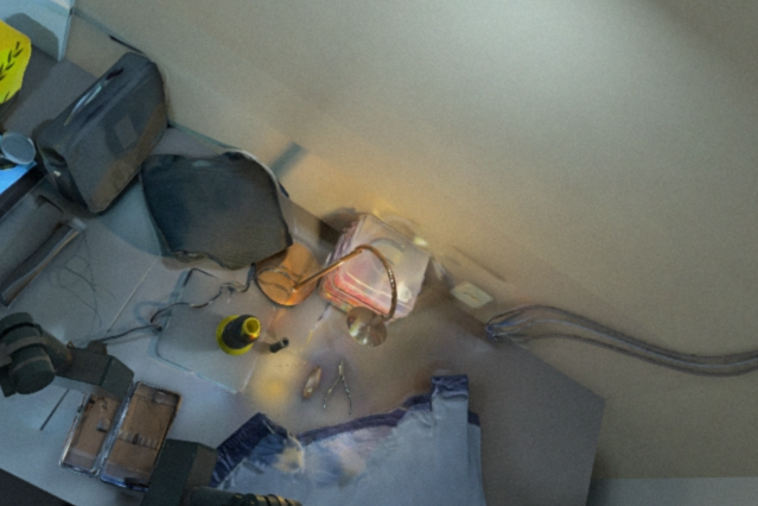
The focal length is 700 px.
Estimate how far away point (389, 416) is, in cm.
136.7
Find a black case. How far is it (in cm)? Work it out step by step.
Location: (113, 146)
Edge pixels: (56, 186), (167, 75)
Size in the image = sqrt((167 - 56)^2 + (186 - 75)^2) = 157 px
True size: about 27.6 cm
Depth = focal length * true size / size in the image = 700 * 27.6 / 157 = 123.1 cm
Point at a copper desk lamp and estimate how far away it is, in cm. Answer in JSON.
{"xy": [292, 258], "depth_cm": 141.0}
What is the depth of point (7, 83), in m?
1.178
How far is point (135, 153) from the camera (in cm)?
130.5
